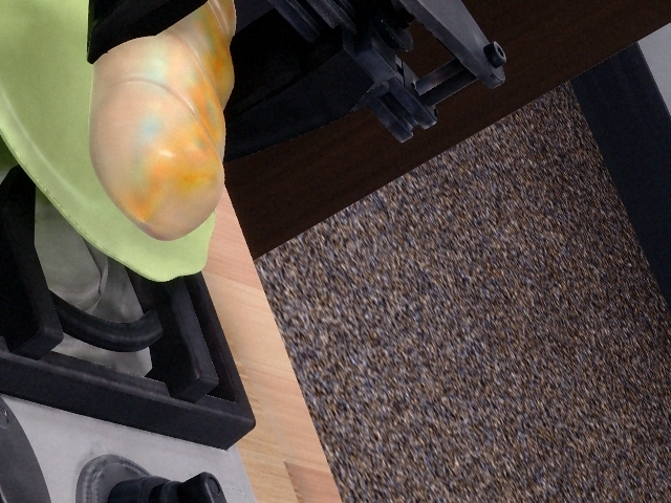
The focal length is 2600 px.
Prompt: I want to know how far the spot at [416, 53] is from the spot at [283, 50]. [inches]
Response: 27.6 in.

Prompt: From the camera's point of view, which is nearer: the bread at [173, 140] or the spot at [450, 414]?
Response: The bread at [173, 140].

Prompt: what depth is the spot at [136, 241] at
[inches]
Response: 23.5 in.

